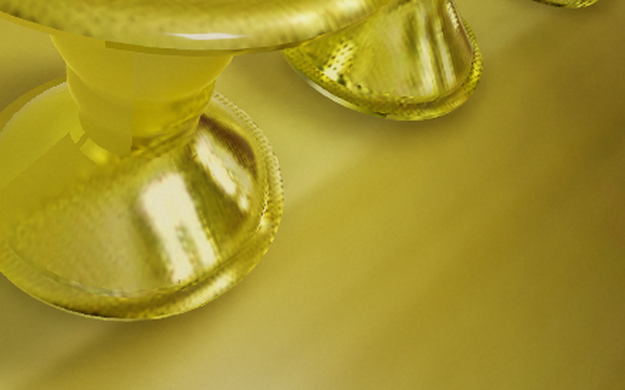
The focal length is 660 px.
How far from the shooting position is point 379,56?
168 millimetres

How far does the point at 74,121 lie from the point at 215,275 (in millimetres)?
40

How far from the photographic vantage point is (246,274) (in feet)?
0.441

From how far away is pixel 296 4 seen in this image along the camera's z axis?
0.230 feet

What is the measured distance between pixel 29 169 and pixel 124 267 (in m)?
0.026

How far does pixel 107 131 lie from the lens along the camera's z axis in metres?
0.113

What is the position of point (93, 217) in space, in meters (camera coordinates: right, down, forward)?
(-0.040, 0.004, 0.119)

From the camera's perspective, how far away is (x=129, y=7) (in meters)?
0.064

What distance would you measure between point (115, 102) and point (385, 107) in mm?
83

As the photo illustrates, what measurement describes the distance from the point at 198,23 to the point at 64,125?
0.217ft

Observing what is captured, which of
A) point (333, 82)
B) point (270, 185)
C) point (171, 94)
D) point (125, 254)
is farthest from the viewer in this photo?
point (333, 82)

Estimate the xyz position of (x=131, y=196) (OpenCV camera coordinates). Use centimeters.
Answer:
(-3.3, 0.0, 11.9)

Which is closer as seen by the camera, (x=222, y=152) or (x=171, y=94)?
(x=171, y=94)

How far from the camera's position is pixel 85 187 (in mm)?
119

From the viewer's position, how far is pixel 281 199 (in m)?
0.147

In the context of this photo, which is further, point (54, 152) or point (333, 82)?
point (333, 82)

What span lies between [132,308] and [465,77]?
0.110 m

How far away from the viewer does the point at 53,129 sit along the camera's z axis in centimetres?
12.3

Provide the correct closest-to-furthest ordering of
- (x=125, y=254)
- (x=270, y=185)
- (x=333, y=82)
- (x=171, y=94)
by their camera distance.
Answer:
1. (x=171, y=94)
2. (x=125, y=254)
3. (x=270, y=185)
4. (x=333, y=82)

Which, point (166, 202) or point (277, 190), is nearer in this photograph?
point (166, 202)

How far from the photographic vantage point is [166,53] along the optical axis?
0.064m

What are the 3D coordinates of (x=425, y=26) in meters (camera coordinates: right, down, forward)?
(0.029, -0.044, 0.169)
